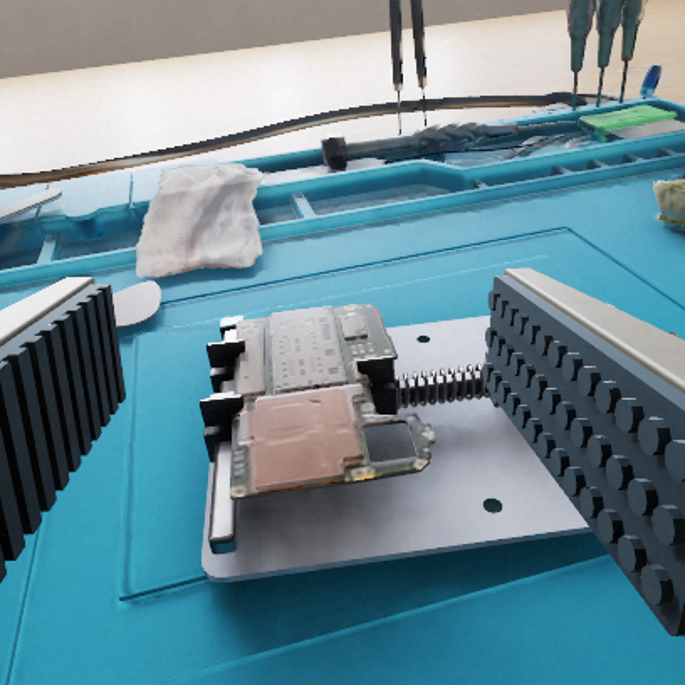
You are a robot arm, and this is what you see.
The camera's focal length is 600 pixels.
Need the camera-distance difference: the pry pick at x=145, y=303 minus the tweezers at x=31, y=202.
About -48 mm.
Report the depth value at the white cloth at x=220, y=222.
About 249 mm.
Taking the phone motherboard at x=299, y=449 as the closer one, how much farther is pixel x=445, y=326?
About 62 mm.
